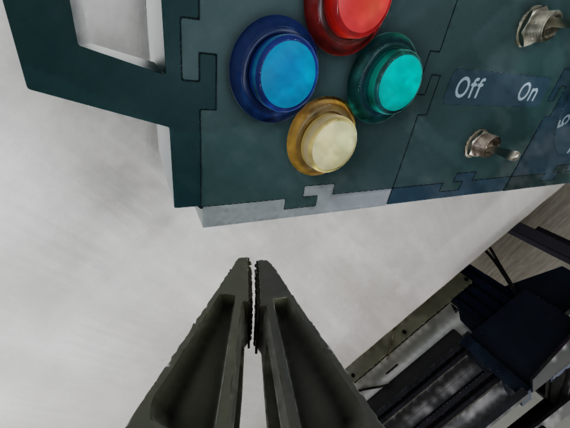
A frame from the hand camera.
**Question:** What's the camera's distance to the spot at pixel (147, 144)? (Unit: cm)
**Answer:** 17.3

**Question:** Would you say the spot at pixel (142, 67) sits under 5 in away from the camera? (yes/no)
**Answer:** yes

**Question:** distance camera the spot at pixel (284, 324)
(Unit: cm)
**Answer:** 8.1

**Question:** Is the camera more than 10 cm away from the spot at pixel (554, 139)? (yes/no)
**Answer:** yes

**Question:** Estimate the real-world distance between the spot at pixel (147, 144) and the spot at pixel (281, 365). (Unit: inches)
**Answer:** 6.3

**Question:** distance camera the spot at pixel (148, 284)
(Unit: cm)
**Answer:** 22.3

